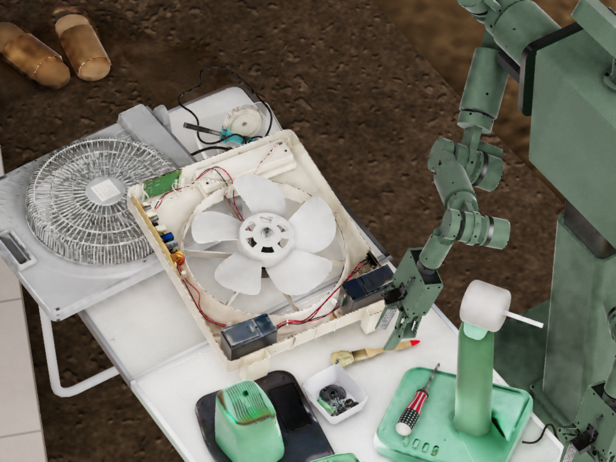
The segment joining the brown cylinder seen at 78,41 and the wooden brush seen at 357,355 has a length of 1.9 metres.
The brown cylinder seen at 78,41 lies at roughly 5.9 metres from the camera.
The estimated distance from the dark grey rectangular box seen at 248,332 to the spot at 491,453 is 0.5 metres.
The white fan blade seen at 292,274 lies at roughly 4.4 metres from the camera.
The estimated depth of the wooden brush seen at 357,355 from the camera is 4.4 metres.
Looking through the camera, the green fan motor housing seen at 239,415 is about 4.1 metres away.
